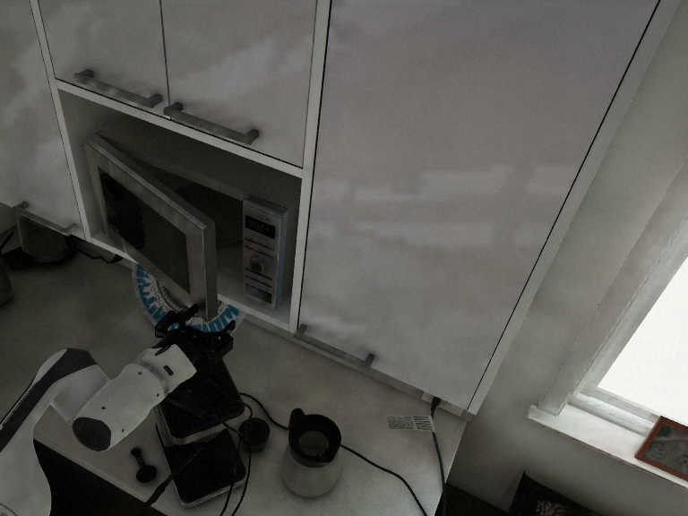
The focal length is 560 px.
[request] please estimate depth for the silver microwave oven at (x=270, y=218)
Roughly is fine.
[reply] 108 cm
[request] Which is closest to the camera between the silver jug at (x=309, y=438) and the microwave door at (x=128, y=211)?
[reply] the microwave door
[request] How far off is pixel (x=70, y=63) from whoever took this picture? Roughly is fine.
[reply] 105 cm
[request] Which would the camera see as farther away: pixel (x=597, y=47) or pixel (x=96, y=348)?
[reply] pixel (x=96, y=348)
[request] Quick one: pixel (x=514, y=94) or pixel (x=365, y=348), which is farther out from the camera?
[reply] pixel (x=365, y=348)
